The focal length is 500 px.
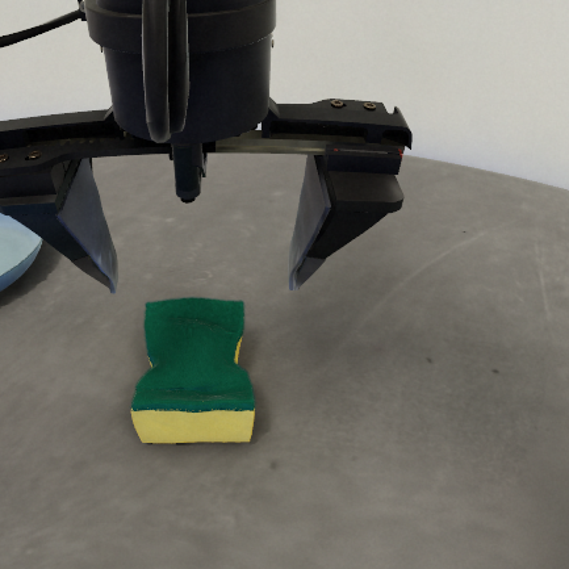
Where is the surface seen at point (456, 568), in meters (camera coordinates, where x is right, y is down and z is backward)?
(0.090, 0.136, -0.209)

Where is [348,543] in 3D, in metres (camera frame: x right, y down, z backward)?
(0.035, 0.125, -0.219)

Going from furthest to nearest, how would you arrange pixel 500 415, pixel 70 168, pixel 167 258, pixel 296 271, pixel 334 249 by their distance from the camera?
pixel 167 258, pixel 500 415, pixel 296 271, pixel 334 249, pixel 70 168

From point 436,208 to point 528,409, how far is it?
0.335 metres

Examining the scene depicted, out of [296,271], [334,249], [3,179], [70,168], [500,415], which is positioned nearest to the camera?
[3,179]

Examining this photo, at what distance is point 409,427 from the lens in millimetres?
289

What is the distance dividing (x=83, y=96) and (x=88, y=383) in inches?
27.91

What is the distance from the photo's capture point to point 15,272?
0.368 metres

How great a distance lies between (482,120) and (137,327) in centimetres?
64.2

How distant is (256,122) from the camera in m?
0.167

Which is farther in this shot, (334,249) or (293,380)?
(293,380)

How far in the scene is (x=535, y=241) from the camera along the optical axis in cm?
54.6

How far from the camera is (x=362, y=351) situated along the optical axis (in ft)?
1.141

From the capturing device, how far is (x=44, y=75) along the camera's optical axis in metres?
0.808

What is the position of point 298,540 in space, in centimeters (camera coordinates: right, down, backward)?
(1.0, 12.3, -21.9)

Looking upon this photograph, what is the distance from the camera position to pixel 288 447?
269mm

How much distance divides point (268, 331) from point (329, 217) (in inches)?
7.12

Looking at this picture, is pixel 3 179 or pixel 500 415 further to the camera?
pixel 500 415

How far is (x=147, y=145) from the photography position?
171 mm

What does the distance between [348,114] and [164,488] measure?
19.8cm

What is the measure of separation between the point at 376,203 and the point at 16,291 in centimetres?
33.2

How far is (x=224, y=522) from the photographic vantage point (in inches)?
8.82

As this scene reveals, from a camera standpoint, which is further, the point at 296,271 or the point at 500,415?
the point at 500,415
